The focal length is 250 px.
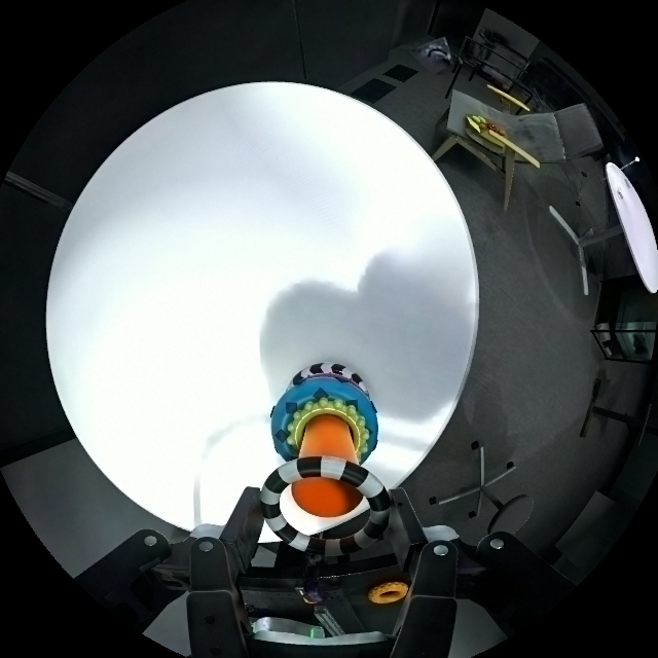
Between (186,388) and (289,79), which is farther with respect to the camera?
(289,79)

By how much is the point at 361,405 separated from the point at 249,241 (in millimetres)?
254

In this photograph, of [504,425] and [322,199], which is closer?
[322,199]

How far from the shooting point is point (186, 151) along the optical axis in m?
0.314

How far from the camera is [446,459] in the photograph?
1.356 metres

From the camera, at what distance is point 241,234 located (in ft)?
1.017

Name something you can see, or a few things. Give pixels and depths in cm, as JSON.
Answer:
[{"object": "yellow ring", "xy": [401, 589], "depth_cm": 29.2}, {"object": "yellow-green ring", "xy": [326, 408], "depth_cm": 18.6}]

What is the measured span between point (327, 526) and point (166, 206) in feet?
1.915

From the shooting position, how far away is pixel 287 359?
30.7 centimetres

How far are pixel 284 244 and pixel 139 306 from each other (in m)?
0.254

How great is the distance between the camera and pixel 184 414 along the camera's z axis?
307mm

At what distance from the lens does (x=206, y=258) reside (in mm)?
310

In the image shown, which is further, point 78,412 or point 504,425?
point 504,425

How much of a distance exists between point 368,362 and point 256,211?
25.8cm

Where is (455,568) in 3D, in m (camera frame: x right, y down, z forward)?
(0.036, 0.068, 0.040)

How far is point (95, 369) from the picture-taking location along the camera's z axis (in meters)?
0.310

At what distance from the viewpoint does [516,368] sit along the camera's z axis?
1.356 meters

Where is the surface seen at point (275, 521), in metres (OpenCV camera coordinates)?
(-0.025, 0.089, 0.088)
